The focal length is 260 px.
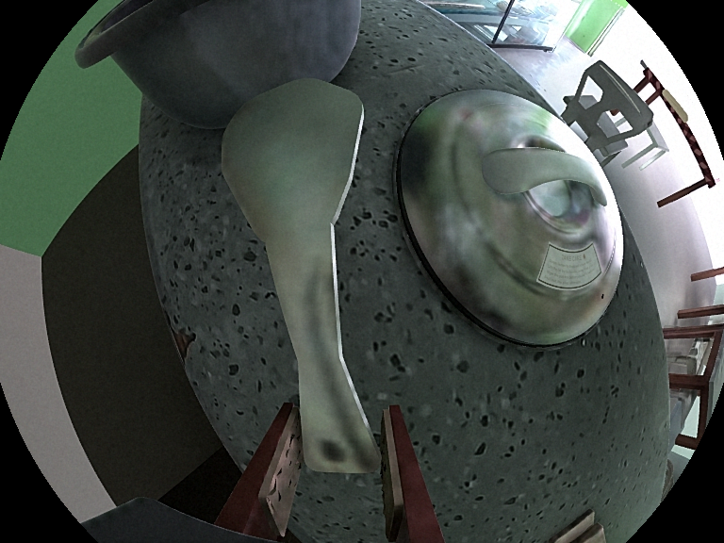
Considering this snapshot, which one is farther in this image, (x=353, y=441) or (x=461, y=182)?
(x=461, y=182)

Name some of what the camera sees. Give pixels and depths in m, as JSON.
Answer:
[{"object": "white rice paddle", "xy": [299, 126], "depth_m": 0.091}, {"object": "silver rice cooker lid", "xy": [496, 203], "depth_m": 0.170}]

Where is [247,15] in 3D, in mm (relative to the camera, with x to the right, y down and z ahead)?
(-74, -166, 98)

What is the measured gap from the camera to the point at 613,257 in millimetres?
171

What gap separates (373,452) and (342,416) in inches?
0.59

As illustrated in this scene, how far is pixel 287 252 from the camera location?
0.083 metres

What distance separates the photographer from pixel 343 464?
66 mm

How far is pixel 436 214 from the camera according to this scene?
18.2 centimetres

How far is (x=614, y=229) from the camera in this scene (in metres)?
0.173

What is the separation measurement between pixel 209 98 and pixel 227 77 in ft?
0.091

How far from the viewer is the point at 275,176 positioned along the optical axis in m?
0.089

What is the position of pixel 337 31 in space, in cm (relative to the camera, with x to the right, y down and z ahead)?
(-2.1, -20.6, 15.6)

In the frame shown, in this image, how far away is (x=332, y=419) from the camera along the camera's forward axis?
70 millimetres

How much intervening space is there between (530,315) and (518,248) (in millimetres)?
52

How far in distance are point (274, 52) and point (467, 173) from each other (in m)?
0.175

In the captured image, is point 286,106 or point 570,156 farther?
point 570,156

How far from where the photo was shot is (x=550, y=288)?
0.536 ft

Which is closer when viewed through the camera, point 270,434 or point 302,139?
point 270,434
